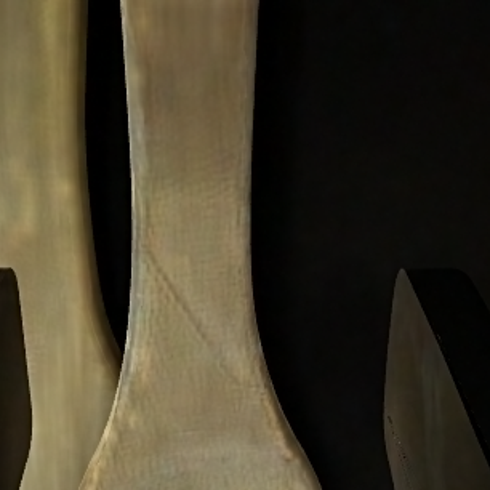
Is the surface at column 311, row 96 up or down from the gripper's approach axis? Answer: up
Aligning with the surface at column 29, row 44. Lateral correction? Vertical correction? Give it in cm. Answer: 2.8 centimetres left; 2.1 centimetres up
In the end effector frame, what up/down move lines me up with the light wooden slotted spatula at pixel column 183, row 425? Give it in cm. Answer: 4.3 centimetres down
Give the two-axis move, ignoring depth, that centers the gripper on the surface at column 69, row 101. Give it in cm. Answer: 2.2 centimetres left; 1.2 centimetres up
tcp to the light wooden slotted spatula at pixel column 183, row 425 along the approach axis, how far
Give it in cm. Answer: 4.6 centimetres
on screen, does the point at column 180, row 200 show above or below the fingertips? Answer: above
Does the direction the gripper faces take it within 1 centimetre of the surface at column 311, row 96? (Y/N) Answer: N
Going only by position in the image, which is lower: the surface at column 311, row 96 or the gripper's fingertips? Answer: the gripper's fingertips
